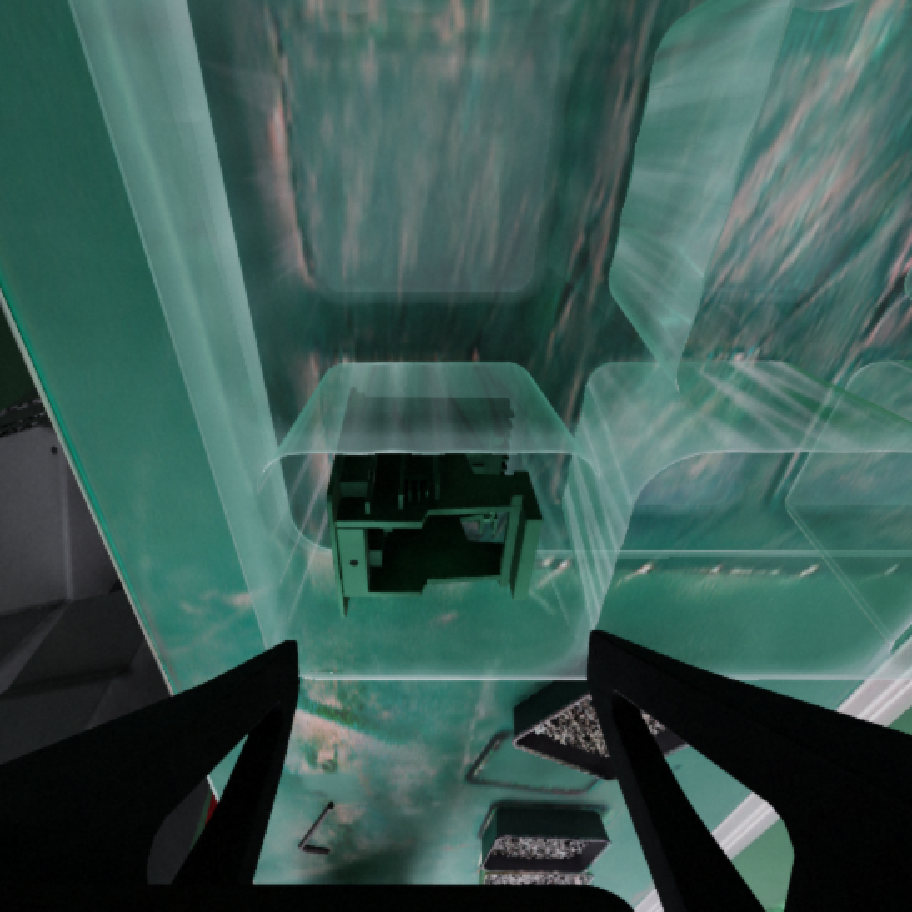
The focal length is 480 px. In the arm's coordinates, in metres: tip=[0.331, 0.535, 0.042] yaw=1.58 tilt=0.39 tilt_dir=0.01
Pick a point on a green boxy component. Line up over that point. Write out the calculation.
Green boxy component: pixel (402, 536)
Spot straight below the gripper: (435, 498)
Error right in the picture: about -0.012 m
Error up in the picture: about -0.008 m
Picture right, in the arm's axes = (cos(yaw), sin(yaw)) = (cos(1.58), sin(1.58)) = (-0.009, 1.000)
Picture up, in the arm's axes = (-sin(yaw), cos(yaw)) = (-1.000, -0.009)
Move = error right * picture right + error up * picture up = -0.012 * (-0.009, 1.000) + (-0.008) * (-1.000, -0.009) = (0.008, -0.012) m
Goal = tip + move = (0.331, 0.535) + (0.008, -0.012) = (0.339, 0.523) m
Length of the move = sqrt(0.008^2 + (-0.012)^2) = 0.014 m
Lined up already (within 0.02 m)? 0.014 < 0.02, so yes
